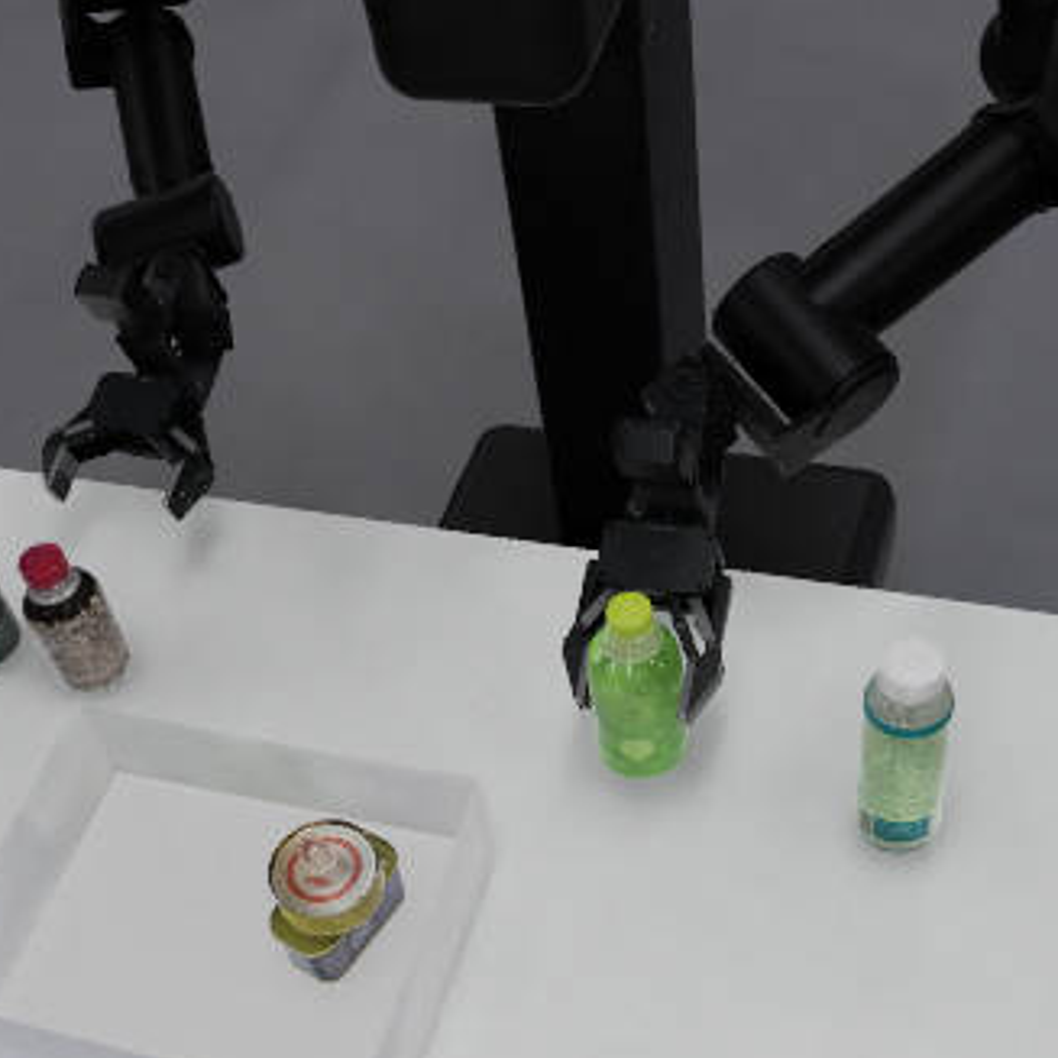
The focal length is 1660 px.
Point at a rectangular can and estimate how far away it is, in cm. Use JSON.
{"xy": [334, 959], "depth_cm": 114.6}
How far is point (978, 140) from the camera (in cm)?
111.4
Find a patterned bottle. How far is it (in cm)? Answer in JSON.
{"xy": [79, 616], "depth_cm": 131.0}
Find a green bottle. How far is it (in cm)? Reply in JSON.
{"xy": [629, 723], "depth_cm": 112.2}
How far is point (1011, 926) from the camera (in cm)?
110.5
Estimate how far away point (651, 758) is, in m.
1.154
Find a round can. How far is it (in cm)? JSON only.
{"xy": [318, 875], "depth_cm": 113.3}
